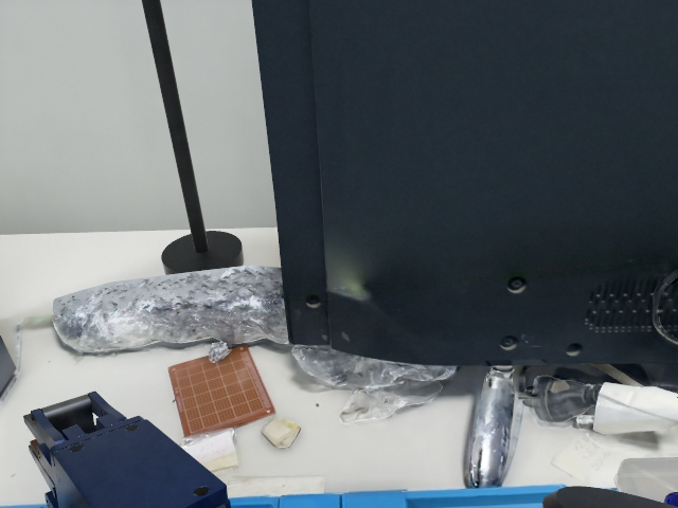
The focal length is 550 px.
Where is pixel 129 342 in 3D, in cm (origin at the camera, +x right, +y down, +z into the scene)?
(-19.1, 8.1, 50.5)

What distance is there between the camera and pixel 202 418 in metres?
0.44

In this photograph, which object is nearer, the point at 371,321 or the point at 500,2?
the point at 500,2

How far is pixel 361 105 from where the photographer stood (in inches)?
13.11

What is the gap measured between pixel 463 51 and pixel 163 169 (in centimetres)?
47.7

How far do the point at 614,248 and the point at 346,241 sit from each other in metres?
0.17

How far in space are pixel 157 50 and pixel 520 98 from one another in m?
0.34

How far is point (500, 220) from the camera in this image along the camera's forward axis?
350 mm

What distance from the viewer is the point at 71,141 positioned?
67.6 centimetres

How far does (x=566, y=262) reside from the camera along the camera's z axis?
0.36 metres

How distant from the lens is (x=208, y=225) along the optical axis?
0.74 m

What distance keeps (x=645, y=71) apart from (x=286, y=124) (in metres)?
0.21

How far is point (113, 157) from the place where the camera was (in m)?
0.69

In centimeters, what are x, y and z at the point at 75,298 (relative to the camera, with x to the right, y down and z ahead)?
(-25.0, 4.3, 52.7)

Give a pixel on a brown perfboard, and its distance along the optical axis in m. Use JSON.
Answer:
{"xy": [208, 386], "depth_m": 0.469}

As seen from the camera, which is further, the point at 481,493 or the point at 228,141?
the point at 228,141

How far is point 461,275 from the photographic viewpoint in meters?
0.37

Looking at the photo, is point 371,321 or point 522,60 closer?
point 522,60
